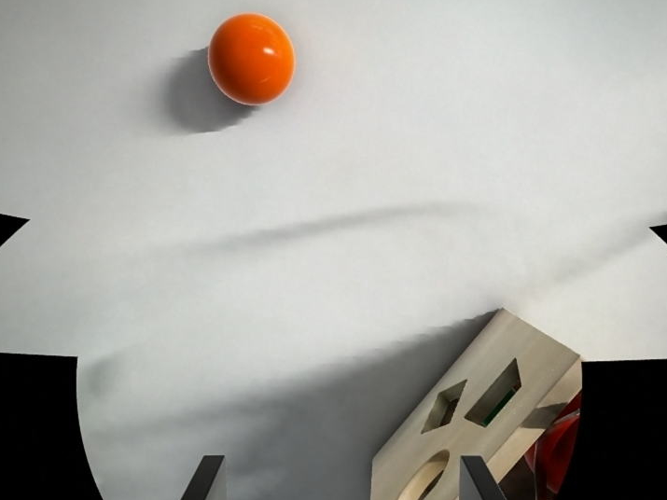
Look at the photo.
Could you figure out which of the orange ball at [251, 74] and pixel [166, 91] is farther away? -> Looks like pixel [166, 91].
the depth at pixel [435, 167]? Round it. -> 34 centimetres from the camera.
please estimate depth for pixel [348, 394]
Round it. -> About 36 centimetres from the camera.
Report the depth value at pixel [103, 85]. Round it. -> I'd say 35 centimetres.
